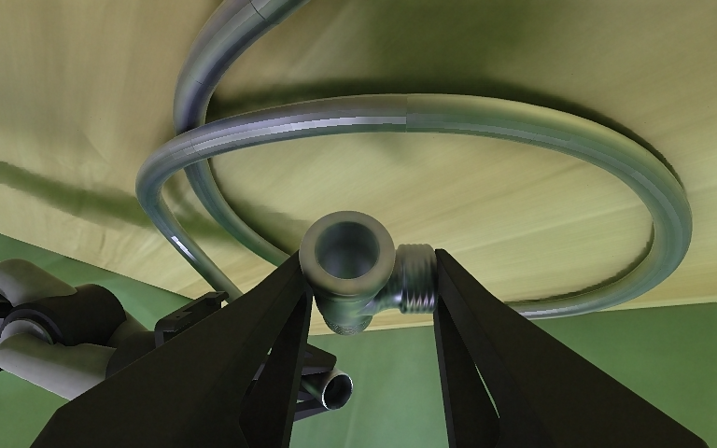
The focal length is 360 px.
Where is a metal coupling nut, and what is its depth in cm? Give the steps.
Location: (333, 399)
Opposite edges: (315, 398), (341, 371)
Size in the image = sqrt((341 - 315)^2 + (398 - 371)^2) = 37 px
True size ≈ 2.3 cm
Depth = focal length * true size / size in the image = 360 * 2.3 / 37 = 22.4 cm
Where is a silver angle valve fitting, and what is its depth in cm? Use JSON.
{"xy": [353, 290], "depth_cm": 9.1}
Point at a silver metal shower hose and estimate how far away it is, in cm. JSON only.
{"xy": [541, 129], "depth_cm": 13.6}
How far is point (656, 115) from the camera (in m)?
0.141
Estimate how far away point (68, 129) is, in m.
0.230
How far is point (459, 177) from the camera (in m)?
0.197
